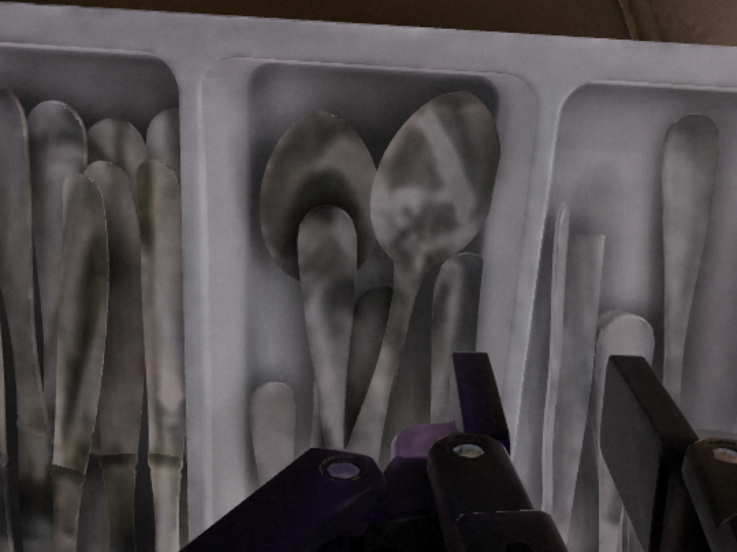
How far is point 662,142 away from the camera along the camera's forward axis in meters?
0.255

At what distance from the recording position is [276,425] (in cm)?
28.5

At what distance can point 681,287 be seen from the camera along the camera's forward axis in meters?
0.263

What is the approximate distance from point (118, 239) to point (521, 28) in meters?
0.776

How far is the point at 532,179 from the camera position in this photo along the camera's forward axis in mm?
217

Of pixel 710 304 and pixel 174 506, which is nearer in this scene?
pixel 710 304

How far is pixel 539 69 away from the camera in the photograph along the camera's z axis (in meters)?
0.208

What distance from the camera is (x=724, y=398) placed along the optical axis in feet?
0.920

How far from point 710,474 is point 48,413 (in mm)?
232

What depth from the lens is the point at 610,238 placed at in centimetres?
26.5

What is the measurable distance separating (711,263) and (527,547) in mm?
200

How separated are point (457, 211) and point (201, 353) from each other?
9.0 centimetres

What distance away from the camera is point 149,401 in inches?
11.07

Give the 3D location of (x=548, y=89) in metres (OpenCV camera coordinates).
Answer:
(0.046, -0.047, 0.210)

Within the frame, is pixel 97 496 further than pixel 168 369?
Yes

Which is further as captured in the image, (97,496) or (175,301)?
(97,496)

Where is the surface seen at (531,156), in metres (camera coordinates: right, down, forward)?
(0.043, -0.031, 0.217)

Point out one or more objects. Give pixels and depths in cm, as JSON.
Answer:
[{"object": "spoon", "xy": [419, 217], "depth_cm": 26.3}, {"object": "forks", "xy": [692, 141], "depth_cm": 25.2}, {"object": "utensil", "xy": [558, 237], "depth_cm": 24.6}, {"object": "knife", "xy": [84, 238], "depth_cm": 25.6}]
